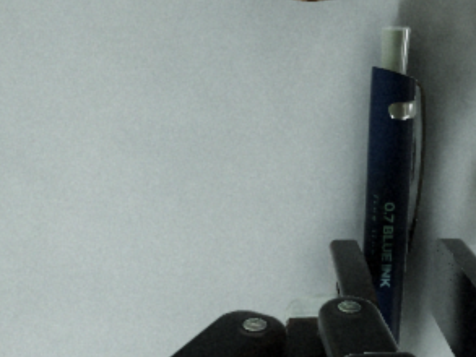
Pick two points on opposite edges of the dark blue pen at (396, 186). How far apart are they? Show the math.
True span ~ 1.5 cm
Opposite edges: (365, 185), (422, 188)
Span in the image = sqrt((422 - 365)**2 + (188 - 185)**2) = 57 px
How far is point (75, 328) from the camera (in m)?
0.18
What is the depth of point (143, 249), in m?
0.18
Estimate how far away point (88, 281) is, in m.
0.18
